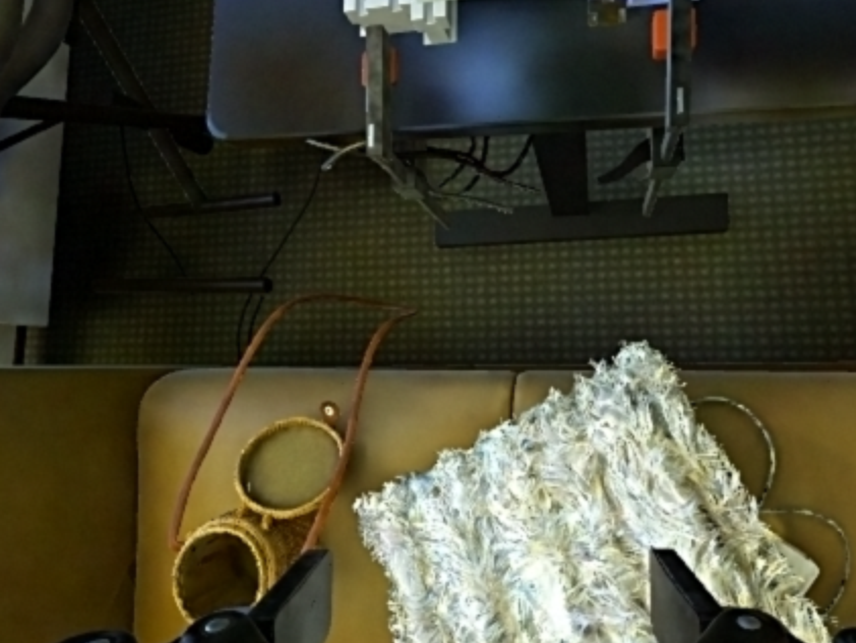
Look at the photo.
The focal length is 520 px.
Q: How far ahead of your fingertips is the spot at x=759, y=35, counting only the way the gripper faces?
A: approximately 24 centimetres
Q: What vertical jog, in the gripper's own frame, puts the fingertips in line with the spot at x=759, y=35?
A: up 31 centimetres
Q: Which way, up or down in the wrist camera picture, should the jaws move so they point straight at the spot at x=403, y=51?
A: up
